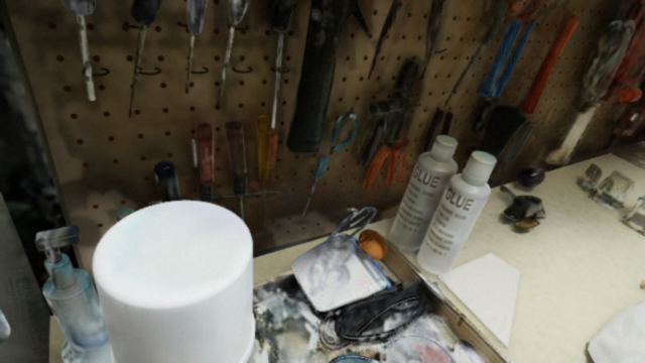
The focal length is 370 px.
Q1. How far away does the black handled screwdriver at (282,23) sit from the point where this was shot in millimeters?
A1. 348

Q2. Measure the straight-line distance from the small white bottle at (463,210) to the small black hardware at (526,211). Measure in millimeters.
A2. 253

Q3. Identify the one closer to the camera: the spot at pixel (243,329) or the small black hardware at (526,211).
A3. spot at pixel (243,329)

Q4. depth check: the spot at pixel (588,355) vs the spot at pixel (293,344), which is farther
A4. spot at pixel (588,355)

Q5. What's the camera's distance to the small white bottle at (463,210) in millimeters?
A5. 451

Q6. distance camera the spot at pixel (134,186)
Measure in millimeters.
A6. 392

